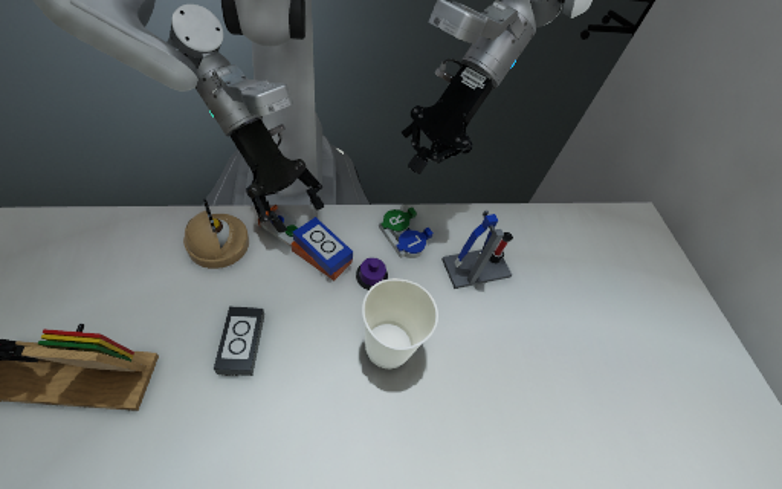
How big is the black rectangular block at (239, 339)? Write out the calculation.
Actual size ≈ 8.7 cm
Edge pixels: (232, 374), (246, 307)
Apparent size = √((246 − 232)² + (374 − 307)²) = 68 px
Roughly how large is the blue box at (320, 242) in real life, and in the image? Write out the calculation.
Actual size ≈ 8.9 cm
Edge pixels: (302, 224), (343, 265)
Apparent size = √((343 − 302)² + (265 − 224)²) = 58 px
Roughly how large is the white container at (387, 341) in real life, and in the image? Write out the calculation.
Actual size ≈ 10.3 cm
Edge pixels: (396, 278), (405, 361)
Apparent size = √((405 − 396)² + (361 − 278)²) = 83 px
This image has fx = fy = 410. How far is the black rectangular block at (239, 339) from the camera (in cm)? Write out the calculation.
Depth = focal length × actual size ÷ apparent size = 410 × 8.7 ÷ 68 = 52.5 cm
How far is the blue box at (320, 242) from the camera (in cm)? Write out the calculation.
Depth = focal length × actual size ÷ apparent size = 410 × 8.9 ÷ 58 = 62.9 cm
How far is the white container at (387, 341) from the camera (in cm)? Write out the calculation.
Depth = focal length × actual size ÷ apparent size = 410 × 10.3 ÷ 83 = 50.9 cm
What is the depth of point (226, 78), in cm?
50.2
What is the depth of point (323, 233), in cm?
60.4
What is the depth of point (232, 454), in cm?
46.2
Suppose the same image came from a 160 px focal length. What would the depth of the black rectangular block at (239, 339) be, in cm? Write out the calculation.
Depth = focal length × actual size ÷ apparent size = 160 × 8.7 ÷ 68 = 20.5 cm
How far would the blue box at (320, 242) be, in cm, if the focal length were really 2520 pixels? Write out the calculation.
Depth = focal length × actual size ÷ apparent size = 2520 × 8.9 ÷ 58 = 386.7 cm
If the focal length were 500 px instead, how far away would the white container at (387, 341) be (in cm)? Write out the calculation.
Depth = focal length × actual size ÷ apparent size = 500 × 10.3 ÷ 83 = 62.0 cm
